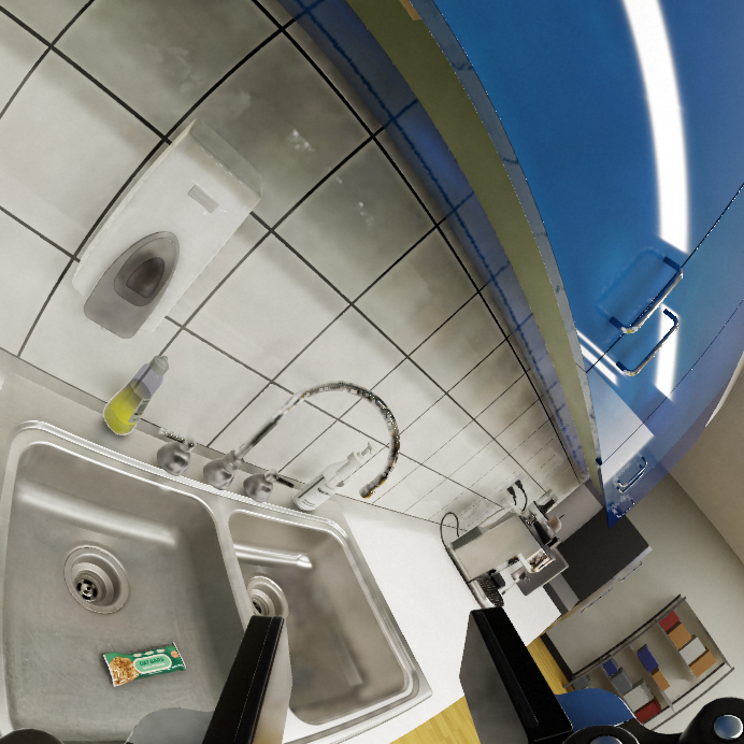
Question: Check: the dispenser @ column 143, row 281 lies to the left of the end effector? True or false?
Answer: true

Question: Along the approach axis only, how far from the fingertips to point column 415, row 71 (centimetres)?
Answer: 23.3 cm forward.

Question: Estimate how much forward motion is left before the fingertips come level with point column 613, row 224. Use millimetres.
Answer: Around 201 mm forward.

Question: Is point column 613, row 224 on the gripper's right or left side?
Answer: Should be right.

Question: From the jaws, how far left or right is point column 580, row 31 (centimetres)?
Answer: About 12.9 cm right.

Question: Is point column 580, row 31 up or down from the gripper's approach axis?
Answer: To aim directly at point column 580, row 31, the end effector must shift, in its own frame, up.

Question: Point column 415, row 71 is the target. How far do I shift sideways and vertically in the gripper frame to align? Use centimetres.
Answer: Move the gripper 5.2 cm right and 32.1 cm up.

